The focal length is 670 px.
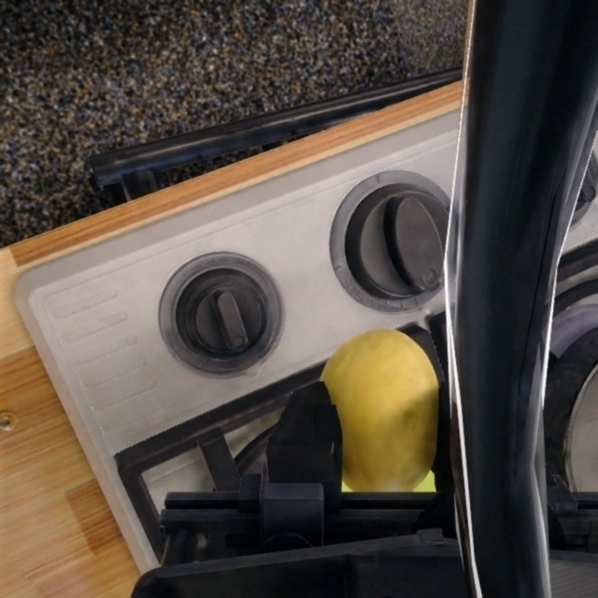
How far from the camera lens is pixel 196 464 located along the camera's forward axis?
10.56 inches

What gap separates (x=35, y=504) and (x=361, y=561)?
19.4 centimetres

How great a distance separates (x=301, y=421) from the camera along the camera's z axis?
0.502ft

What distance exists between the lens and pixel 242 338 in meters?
0.244

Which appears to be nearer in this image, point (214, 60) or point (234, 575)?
point (234, 575)

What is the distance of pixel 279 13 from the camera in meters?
0.790

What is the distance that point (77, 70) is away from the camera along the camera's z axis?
2.412 ft

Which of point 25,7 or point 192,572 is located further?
point 25,7

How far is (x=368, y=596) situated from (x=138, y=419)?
17.1 cm

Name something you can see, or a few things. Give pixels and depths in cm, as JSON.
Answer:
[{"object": "stove knob", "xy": [220, 306], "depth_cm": 24.0}]

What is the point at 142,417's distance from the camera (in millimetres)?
260

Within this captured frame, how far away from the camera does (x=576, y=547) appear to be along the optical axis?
13.4 centimetres

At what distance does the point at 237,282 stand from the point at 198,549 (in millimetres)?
132

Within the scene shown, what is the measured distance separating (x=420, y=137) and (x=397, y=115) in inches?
0.62

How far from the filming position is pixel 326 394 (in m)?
0.167

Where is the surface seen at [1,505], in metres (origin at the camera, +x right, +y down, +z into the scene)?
(-0.116, 0.080, 0.260)

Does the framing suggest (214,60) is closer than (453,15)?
Yes

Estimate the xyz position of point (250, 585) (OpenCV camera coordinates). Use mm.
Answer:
(-8, 49, 115)
